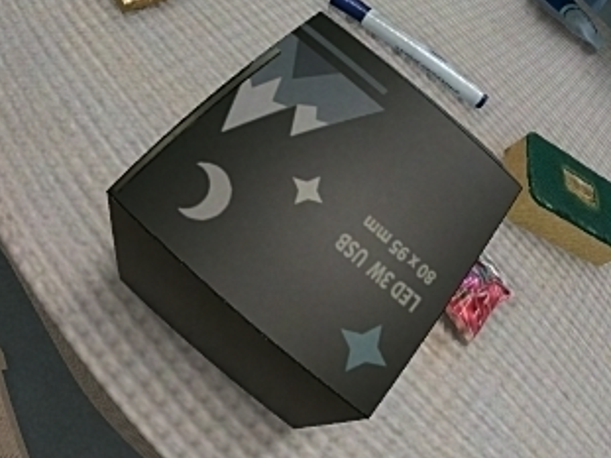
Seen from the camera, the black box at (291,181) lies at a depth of 148 mm.
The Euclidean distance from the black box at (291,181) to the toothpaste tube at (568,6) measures 489 mm.
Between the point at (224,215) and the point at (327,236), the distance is 32 mm.
